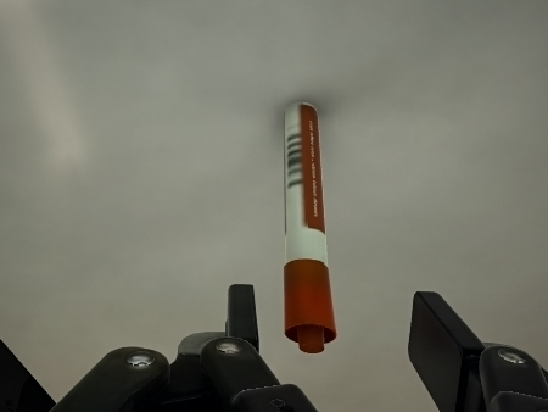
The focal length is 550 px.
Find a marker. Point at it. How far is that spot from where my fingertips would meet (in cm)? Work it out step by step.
Where the fingertips would meet: pixel (329, 314), depth ≈ 16.7 cm
Marker: pixel (309, 218), depth ≈ 22.7 cm
Forward = object depth - fingertip depth = 22.7 - 16.7 = 6.0 cm
Right of the fingertips ≈ 0.2 cm
Down from the fingertips ≈ -2.4 cm
Total distance = √(forward² + right² + down²) = √(6.0² + 0.2² + (-2.4)²) = 6.5 cm
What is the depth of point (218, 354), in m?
0.113
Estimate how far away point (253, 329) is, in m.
0.130
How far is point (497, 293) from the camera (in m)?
0.425
